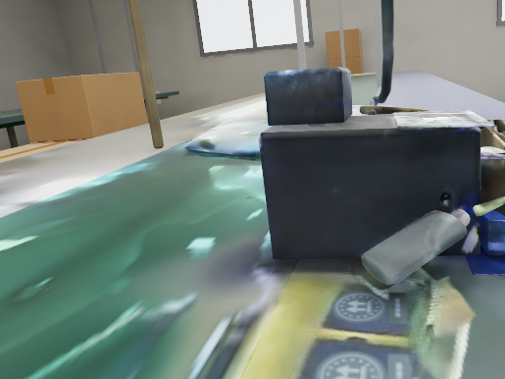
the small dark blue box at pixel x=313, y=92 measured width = 4cm.
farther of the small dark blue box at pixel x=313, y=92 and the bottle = The small dark blue box.
